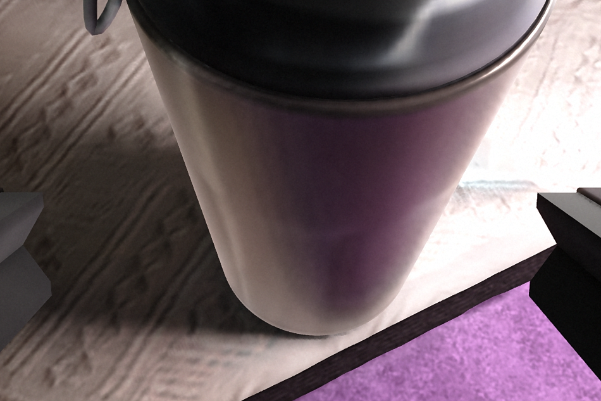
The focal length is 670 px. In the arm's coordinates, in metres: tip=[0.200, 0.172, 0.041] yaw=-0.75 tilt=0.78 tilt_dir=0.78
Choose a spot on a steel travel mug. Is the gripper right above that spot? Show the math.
Steel travel mug: at (310, 206)
Where the gripper would land: (281, 373)
Gap right in the picture ≈ 0.004 m
Gap up in the picture ≈ 0.006 m
Picture right, in the arm's axes = (cos(yaw), sin(yaw)) = (cos(-0.75), sin(-0.75)) = (0.732, -0.682)
Picture up, in the arm's axes = (-sin(yaw), cos(yaw)) = (0.682, 0.732)
Move = gap right · picture right + gap up · picture up = 0.004 · (0.732, -0.682) + 0.006 · (0.682, 0.732) = (0.007, 0.002) m
Goal = tip + move = (0.200, 0.172) + (0.007, 0.002) = (0.207, 0.174) m
Length of the move = √(0.007² + 0.002²) = 0.007 m
Lined up (within 0.02 m)? 0.007 < 0.02, so yes
